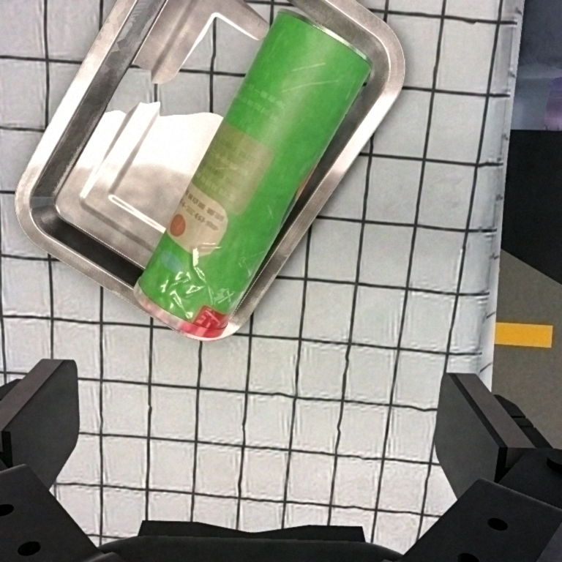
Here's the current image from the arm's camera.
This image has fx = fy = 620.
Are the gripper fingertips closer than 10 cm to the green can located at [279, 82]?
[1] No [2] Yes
1
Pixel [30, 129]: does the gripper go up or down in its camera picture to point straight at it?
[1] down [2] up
2
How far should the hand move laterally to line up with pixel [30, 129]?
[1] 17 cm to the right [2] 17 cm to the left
2
